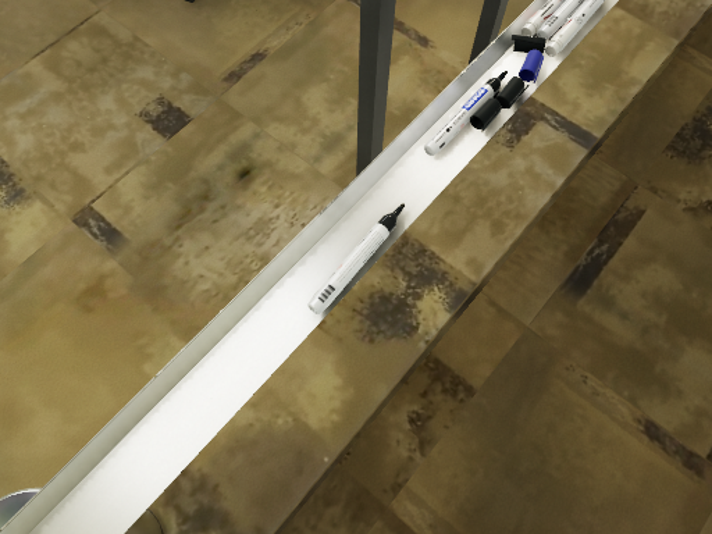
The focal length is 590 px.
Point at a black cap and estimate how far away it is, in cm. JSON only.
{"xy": [524, 43], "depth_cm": 60.2}
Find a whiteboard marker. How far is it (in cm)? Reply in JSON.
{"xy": [565, 29], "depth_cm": 60.4}
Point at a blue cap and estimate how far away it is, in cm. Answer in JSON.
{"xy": [526, 71], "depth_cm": 60.0}
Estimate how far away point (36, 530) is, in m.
0.43
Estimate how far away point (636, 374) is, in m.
1.31
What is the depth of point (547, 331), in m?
1.35
